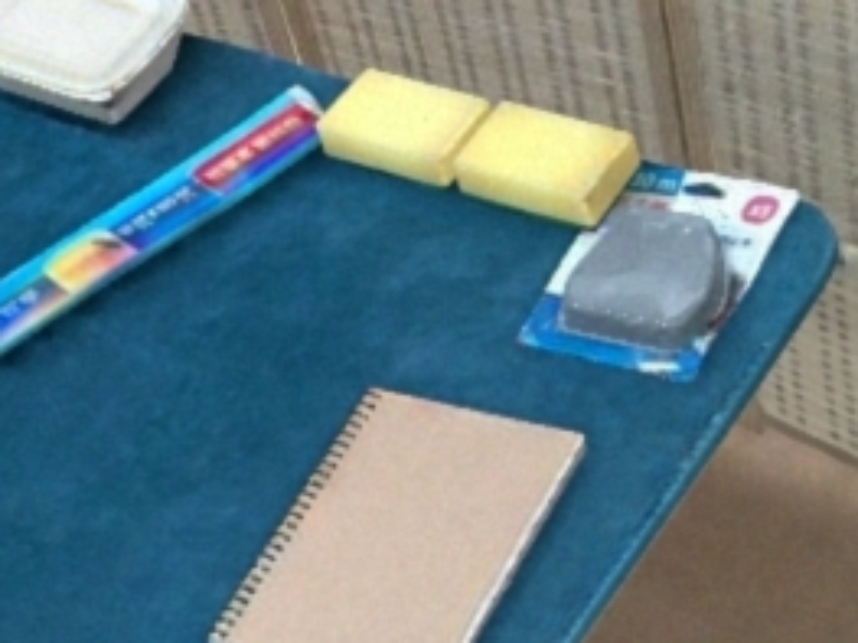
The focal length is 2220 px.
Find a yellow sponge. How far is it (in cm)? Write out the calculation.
Location: (546, 174)
Endpoints: (466, 146), (626, 187)
Size in pixels = sqrt((626 - 466)^2 + (187 - 146)^2) = 165 px
Physical size ≈ 11.4 cm
Distance = focal length * physical size / size in pixels = 2220 * 11.4 / 165 = 153.4 cm
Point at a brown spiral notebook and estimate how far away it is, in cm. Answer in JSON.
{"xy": [468, 501], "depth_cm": 133.1}
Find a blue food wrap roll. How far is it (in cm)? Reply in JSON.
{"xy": [53, 285], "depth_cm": 152.3}
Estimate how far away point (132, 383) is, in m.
1.489
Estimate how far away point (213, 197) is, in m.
1.554
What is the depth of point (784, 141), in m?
1.926
